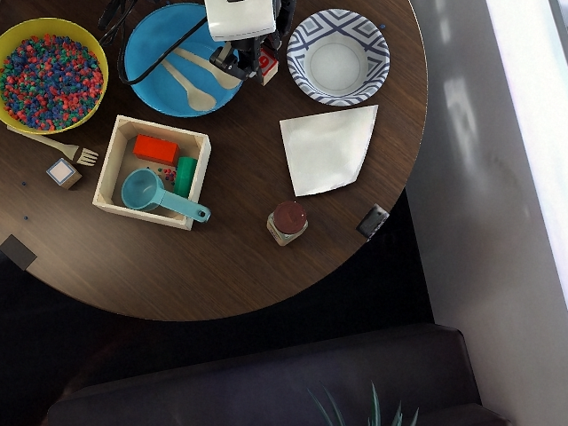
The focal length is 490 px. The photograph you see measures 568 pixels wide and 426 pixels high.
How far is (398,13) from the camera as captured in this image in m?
0.82

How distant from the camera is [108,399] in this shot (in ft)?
4.29

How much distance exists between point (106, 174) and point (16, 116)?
0.16 meters

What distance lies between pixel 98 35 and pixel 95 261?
14.02 inches

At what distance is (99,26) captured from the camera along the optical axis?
0.60 meters

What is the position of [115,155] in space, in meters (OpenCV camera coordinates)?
(-0.243, -0.083, 0.709)

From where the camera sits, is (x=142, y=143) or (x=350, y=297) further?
(x=350, y=297)

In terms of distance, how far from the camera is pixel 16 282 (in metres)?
1.71

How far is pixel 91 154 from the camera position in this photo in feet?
2.44

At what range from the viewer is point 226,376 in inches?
52.62

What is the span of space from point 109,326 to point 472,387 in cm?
117.7

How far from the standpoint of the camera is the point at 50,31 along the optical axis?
2.370ft

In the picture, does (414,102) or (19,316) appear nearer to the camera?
(414,102)

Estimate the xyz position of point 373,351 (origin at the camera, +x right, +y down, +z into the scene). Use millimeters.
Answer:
(248, 383, 1373)

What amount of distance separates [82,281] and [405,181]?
507mm

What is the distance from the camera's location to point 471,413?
1.26 metres

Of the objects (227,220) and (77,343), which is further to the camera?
(77,343)
